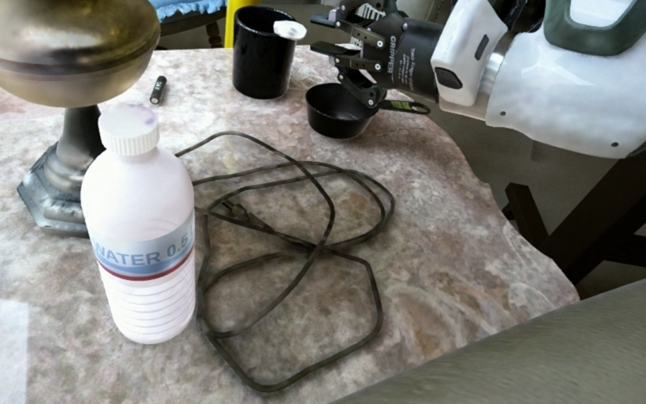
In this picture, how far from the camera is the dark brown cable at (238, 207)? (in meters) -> Approximately 0.436 m
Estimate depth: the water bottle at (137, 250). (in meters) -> Approximately 0.248 m
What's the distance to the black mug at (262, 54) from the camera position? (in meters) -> Approximately 0.535 m
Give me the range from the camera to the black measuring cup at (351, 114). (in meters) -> Approximately 0.600 m
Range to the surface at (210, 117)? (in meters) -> Approximately 0.543 m
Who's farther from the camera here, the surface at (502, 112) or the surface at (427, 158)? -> The surface at (427, 158)
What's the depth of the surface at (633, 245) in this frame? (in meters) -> Approximately 0.989 m
